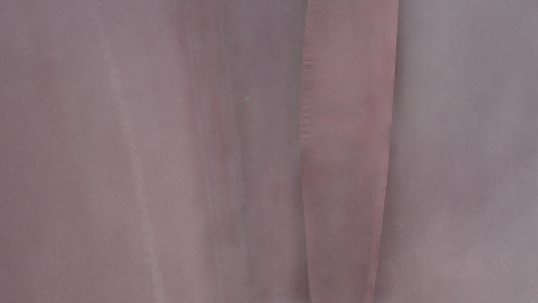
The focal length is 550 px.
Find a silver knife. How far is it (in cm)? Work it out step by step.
Position in the image: (349, 200)
Edges: (303, 215), (382, 220)
Apparent span = √((382 - 303)² + (220 - 215)²) = 79 px
Actual span ≈ 1.5 cm
Distance from the camera = focal length · actual span / apparent span = 550 · 1.5 / 79 = 10.4 cm
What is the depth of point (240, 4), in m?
0.095
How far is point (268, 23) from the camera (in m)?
0.096
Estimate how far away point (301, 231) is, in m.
0.107
